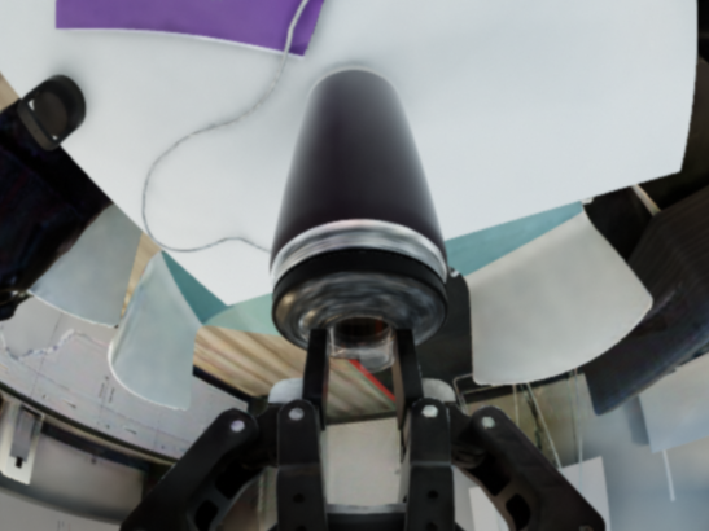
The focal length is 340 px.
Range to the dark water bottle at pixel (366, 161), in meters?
0.151m.
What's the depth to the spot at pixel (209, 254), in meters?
0.452m.
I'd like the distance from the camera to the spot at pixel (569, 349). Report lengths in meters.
0.683m.
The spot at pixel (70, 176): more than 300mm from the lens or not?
Yep.
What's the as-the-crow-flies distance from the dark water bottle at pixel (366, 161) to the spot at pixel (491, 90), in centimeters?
22.0cm.
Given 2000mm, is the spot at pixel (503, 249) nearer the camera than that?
Yep.
